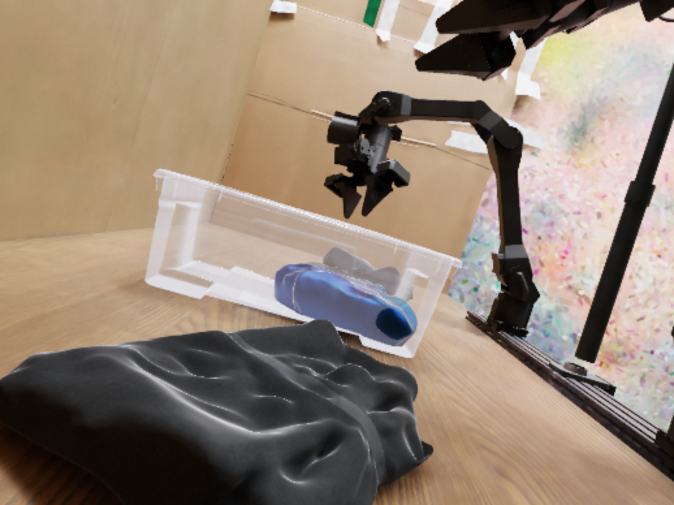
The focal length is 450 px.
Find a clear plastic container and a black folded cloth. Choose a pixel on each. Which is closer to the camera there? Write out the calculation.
Clear plastic container: pixel (342, 270), depth ≈ 54.6 cm
Black folded cloth: pixel (186, 453), depth ≈ 16.5 cm
Depths: 16.5 < 54.6
Closer to the camera: black folded cloth
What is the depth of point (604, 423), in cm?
52.5
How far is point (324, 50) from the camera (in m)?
1.435
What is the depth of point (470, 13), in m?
0.346
